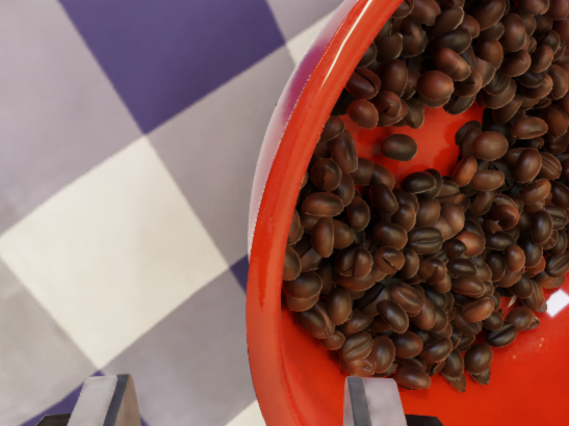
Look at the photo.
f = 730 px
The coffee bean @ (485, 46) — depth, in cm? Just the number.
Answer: 17.8
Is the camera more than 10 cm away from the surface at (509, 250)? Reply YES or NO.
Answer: YES
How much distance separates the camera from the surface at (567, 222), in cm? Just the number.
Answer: 22.2
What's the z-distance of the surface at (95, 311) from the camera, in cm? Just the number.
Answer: 17.6
